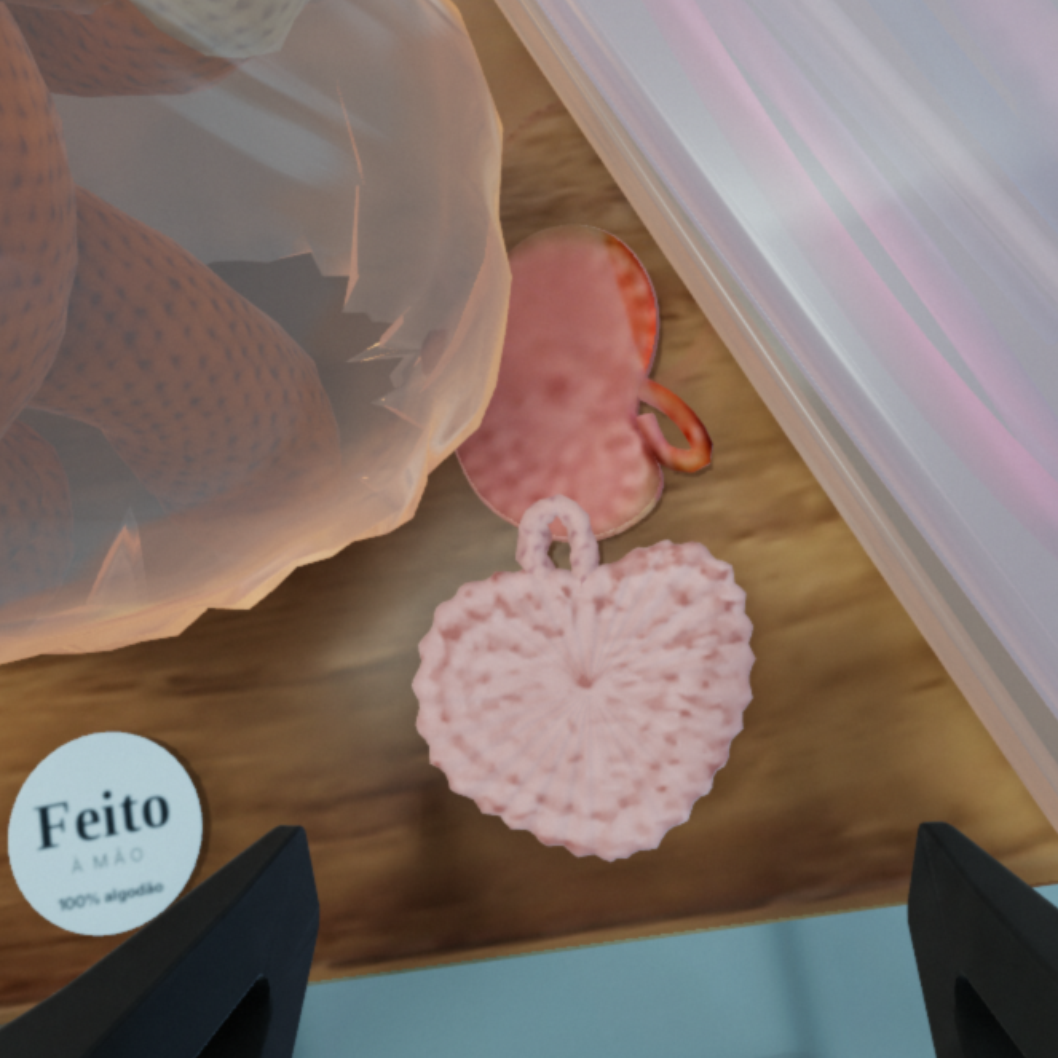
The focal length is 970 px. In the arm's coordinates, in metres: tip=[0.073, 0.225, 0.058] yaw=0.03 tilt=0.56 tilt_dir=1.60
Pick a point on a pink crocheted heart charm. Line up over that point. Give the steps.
Pink crocheted heart charm: pixel (632, 699)
Where the gripper would land: (613, 810)
Offset right in the picture: about 0.002 m
Offset up in the picture: about 0.016 m
Picture right, in the arm's axes = (cos(yaw), sin(yaw)) = (cos(0.03), sin(0.03)) = (1.000, 0.030)
Picture up, in the arm's axes = (-sin(yaw), cos(yaw)) = (-0.030, 1.000)
Move = offset right * picture right + offset up * picture up = 0.002 * (1.000, 0.030) + 0.016 * (-0.030, 1.000) = (0.002, 0.016) m
Target = tip + move = (0.073, 0.225) + (0.002, 0.016) = (0.075, 0.241) m
Length of the move = sqrt(0.002^2 + 0.016^2) = 0.016 m
Lined up already (within 0.02 m)? 0.016 < 0.02, so yes
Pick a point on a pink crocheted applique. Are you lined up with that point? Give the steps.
Pink crocheted applique: pixel (575, 297)
Where the gripper would land: (613, 810)
Offset right in the picture: about -0.006 m
Offset up in the picture: about 0.077 m
Picture right, in the arm's axes = (cos(yaw), sin(yaw)) = (cos(0.03), sin(0.03)) = (1.000, 0.030)
Picture up, in the arm's axes = (-sin(yaw), cos(yaw)) = (-0.030, 1.000)
Move = offset right * picture right + offset up * picture up = -0.006 * (1.000, 0.030) + 0.077 * (-0.030, 1.000) = (-0.008, 0.077) m
Target = tip + move = (0.073, 0.225) + (-0.008, 0.077) = (0.065, 0.302) m
Length of the move = sqrt((-0.008)^2 + 0.077^2) = 0.077 m
Lined up (within 0.02 m)? 0.077 >= 0.02, so no
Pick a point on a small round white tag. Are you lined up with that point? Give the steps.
Small round white tag: pixel (107, 849)
Where the gripper would land: (613, 810)
Offset right in the picture: about -0.075 m
Offset up in the picture: about -0.006 m
Picture right, in the arm's axes = (cos(yaw), sin(yaw)) = (cos(0.03), sin(0.03)) = (1.000, 0.030)
Picture up, in the arm's axes = (-sin(yaw), cos(yaw)) = (-0.030, 1.000)
Move = offset right * picture right + offset up * picture up = -0.075 * (1.000, 0.030) + (-0.006) * (-0.030, 1.000) = (-0.075, -0.008) m
Target = tip + move = (0.073, 0.225) + (-0.075, -0.008) = (-0.002, 0.217) m
Length of the move = sqrt((-0.075)^2 + (-0.008)^2) = 0.075 m
Lined up (within 0.02 m)? 0.075 >= 0.02, so no
